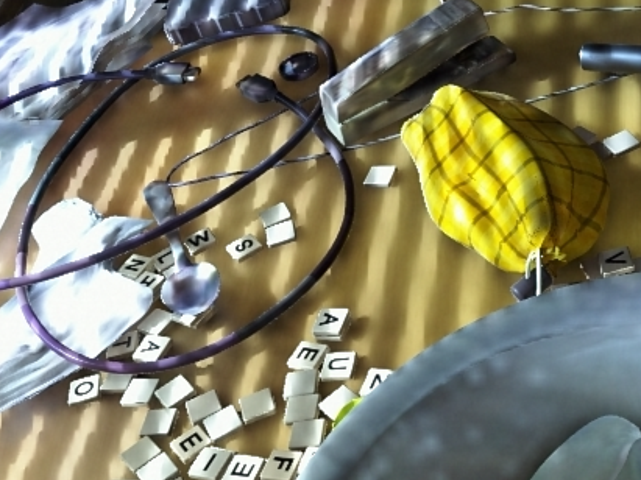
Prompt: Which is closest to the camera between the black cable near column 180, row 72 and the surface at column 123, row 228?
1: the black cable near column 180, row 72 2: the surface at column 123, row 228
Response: 2: the surface at column 123, row 228

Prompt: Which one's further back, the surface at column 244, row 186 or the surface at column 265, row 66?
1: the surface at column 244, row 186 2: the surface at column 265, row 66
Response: 2: the surface at column 265, row 66

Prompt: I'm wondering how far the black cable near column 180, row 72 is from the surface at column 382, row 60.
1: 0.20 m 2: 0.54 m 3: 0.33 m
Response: 1: 0.20 m

